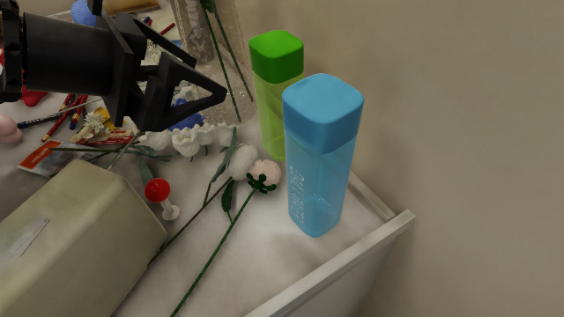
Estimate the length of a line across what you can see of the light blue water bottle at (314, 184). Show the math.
Actual size ≈ 6.7 cm
Endpoints: (287, 182), (347, 187)
Size in the image = √((347 − 287)² + (187 − 182)²) = 60 px
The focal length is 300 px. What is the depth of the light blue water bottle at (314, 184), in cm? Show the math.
Distance = focal length × actual size ÷ size in the image = 300 × 6.7 ÷ 60 = 33.5 cm
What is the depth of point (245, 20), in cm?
54.6
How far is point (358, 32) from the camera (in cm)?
32.1
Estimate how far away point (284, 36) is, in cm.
35.8
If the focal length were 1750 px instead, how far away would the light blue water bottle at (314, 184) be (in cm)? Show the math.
Distance = focal length × actual size ÷ size in the image = 1750 × 6.7 ÷ 60 = 195.4 cm
